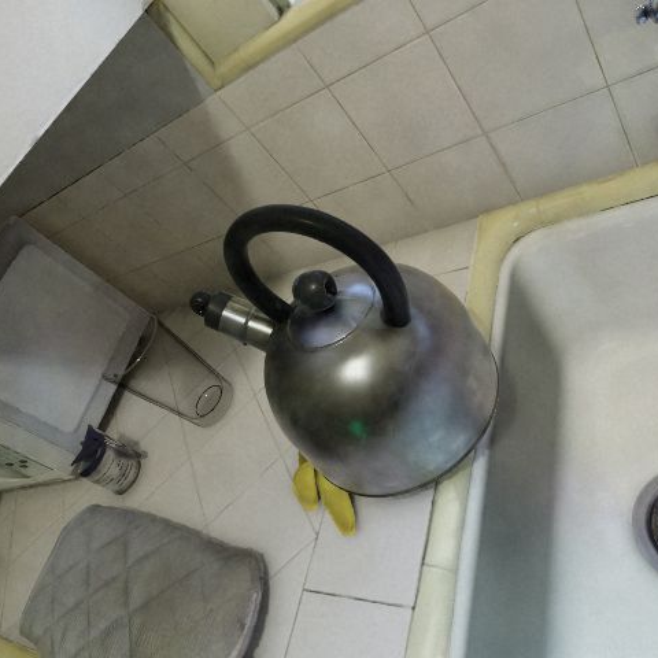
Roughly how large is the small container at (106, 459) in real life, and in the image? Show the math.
Physical size ≈ 7.9 cm
Opposite edges: (82, 448), (136, 477)
Apparent size = √((136 - 82)² + (477 - 448)²) = 61 px
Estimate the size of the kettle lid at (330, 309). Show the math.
Physical size ≈ 5.1 cm
Opposite edges: (328, 345), (333, 278)
Apparent size = √((333 - 328)² + (345 - 278)²) = 67 px
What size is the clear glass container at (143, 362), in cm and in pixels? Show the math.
Physical size ≈ 15.1 cm
Opposite edges: (117, 337), (214, 423)
Apparent size = √((214 - 117)² + (423 - 337)²) = 130 px
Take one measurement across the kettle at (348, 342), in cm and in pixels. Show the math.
Physical size ≈ 16.6 cm
Opposite edges: (264, 384), (452, 291)
Apparent size = √((452 - 264)² + (384 - 291)²) = 210 px
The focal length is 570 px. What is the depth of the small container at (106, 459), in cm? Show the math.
Distance = focal length × physical size / apparent size = 570 × 7.9 / 61 = 73.8 cm
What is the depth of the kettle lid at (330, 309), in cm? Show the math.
Distance = focal length × physical size / apparent size = 570 × 5.1 / 67 = 43.4 cm
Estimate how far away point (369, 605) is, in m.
0.43
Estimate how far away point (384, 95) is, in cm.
52.6
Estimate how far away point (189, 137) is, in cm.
63.0
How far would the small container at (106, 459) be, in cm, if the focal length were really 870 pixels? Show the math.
Distance = focal length × physical size / apparent size = 870 × 7.9 / 61 = 112.7 cm
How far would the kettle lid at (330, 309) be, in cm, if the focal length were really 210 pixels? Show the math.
Distance = focal length × physical size / apparent size = 210 × 5.1 / 67 = 16.0 cm
